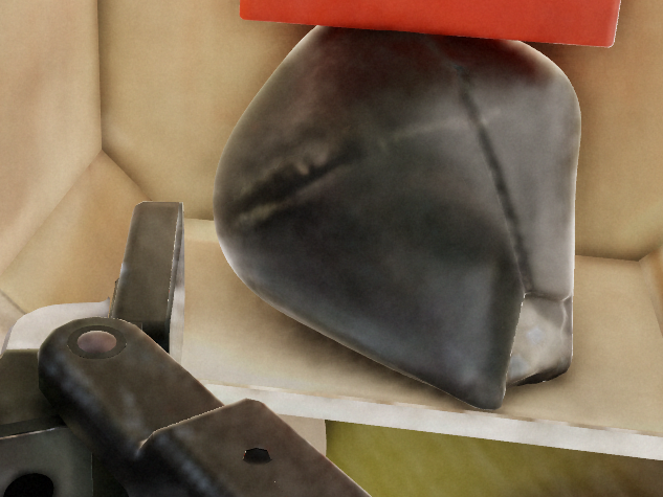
Q: Which is closest to the camera between the spot at <327, 117> and the spot at <16, 492>?
A: Pretty sure it's the spot at <16, 492>.
Q: Of the spot at <225, 367> and the spot at <285, 447>, which is a longer way from the camera?
A: It's the spot at <225, 367>.
Q: What's farther from the viewpoint: the spot at <175, 354> or the spot at <359, 3>?
A: That's the spot at <359, 3>.
Q: Need depth of the black pouch at <414, 187> from the camera.
A: Close to 0.168 m.
Q: Depth reading at the spot at <647, 450>?
A: Somewhere near 0.175 m.
